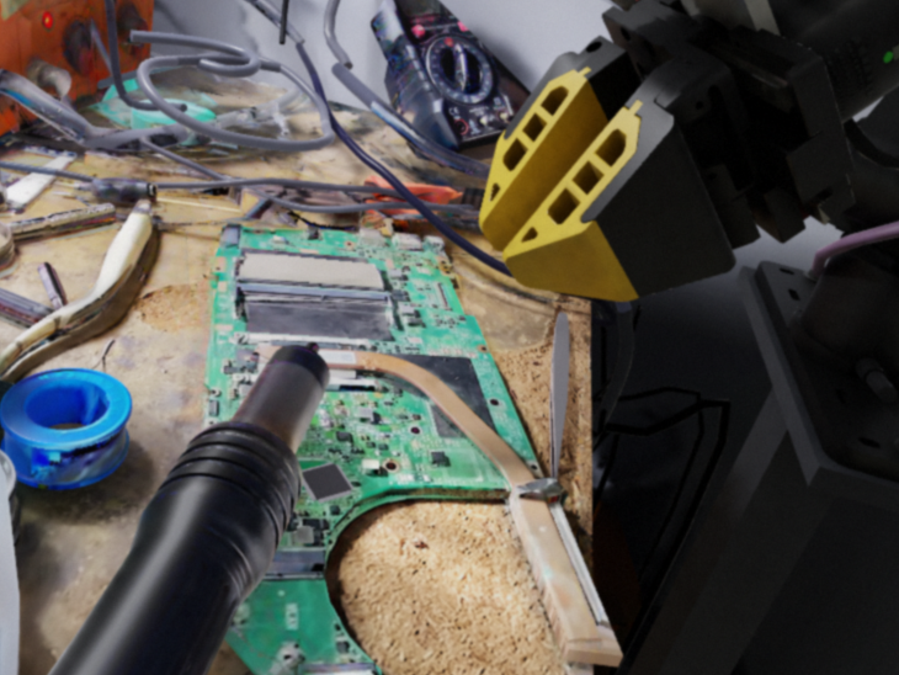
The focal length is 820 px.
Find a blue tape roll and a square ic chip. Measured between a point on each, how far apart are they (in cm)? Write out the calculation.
Blue tape roll: pixel (78, 400), depth ≈ 28.6 cm
Square ic chip: pixel (329, 484), depth ≈ 28.3 cm
Gap across the image ≈ 9.2 cm
Depth gap = 28.6 - 28.3 = 0.3 cm
Straight-line distance = sqrt(gap across the image^2 + depth gap^2) = sqrt(9.2^2 + 0.3^2) = 9.2 cm
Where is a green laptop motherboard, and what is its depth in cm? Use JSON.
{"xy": [427, 367], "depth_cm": 35.9}
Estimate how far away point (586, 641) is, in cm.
24.8
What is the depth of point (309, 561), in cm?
25.2
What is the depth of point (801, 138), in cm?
23.4
